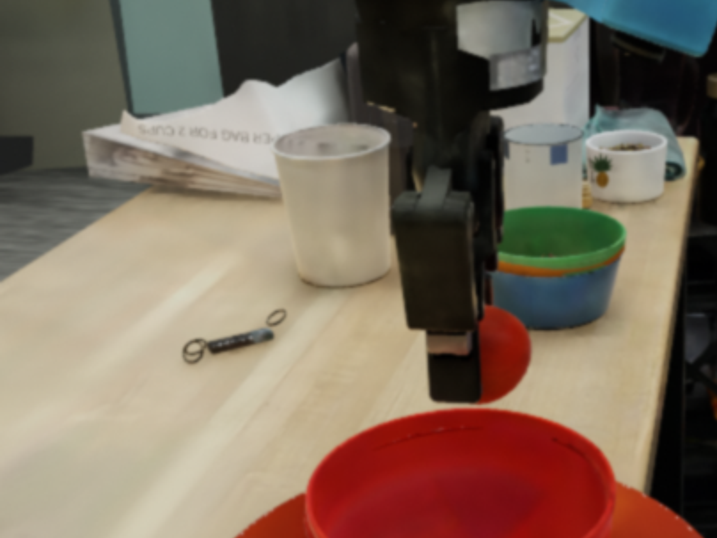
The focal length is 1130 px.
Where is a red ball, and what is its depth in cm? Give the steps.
Pixel: (499, 327)
Edges: (497, 399), (508, 312)
Size in the image = sqrt((508 - 497)^2 + (399 - 312)^2) = 88 px
Physical size: about 3.7 cm
Distance = focal length * physical size / size in the image = 1130 * 3.7 / 88 = 47.5 cm
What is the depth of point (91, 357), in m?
0.851
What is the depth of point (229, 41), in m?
1.769
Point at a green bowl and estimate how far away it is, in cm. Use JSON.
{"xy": [597, 235], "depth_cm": 91.4}
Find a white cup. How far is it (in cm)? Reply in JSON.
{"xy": [325, 178], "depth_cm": 91.6}
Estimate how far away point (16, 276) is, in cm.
101.8
